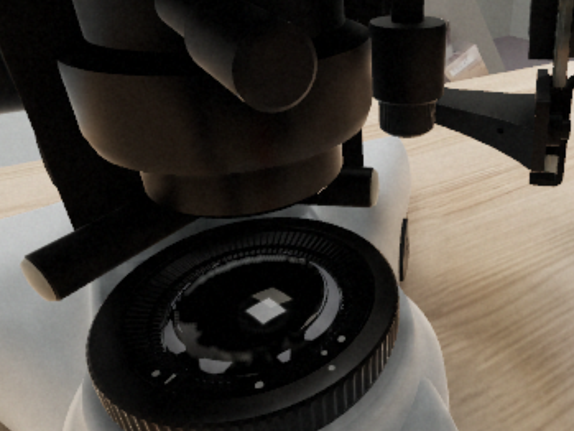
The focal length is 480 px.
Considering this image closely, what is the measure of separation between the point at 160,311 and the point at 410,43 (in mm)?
98

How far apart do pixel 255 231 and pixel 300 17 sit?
0.241 feet

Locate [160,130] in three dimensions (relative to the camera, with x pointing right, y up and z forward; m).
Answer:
(-0.016, 0.012, 0.072)

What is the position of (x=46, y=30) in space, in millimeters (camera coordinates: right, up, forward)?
(-40, 33, 96)

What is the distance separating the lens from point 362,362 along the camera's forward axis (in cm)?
9.1

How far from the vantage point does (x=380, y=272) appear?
112 millimetres

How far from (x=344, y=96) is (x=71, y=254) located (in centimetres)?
5.2

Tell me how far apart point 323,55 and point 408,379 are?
0.228 ft

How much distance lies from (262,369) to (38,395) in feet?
0.304

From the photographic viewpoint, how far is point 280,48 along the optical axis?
0.042 metres

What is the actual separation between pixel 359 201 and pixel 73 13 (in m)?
0.063

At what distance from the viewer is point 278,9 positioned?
0.068 m

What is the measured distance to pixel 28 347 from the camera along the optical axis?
172mm

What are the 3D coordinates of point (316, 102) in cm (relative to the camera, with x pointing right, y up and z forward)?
(0.5, 1.7, 7.2)

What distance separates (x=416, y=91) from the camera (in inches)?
5.69

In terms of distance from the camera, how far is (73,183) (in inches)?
4.35

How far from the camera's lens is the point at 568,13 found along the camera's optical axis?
16.0 centimetres

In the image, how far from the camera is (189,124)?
70 mm
